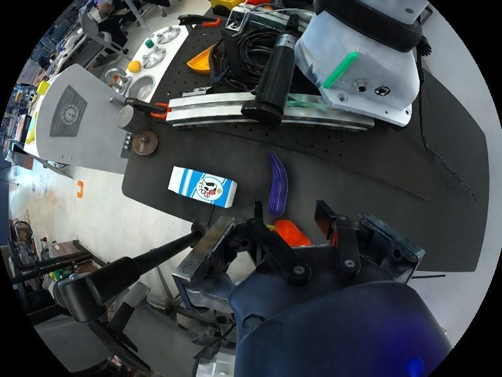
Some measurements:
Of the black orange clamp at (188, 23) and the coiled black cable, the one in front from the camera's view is the coiled black cable.
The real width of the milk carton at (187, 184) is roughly 3.9 centimeters.
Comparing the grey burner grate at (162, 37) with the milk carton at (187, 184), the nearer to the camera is the milk carton.
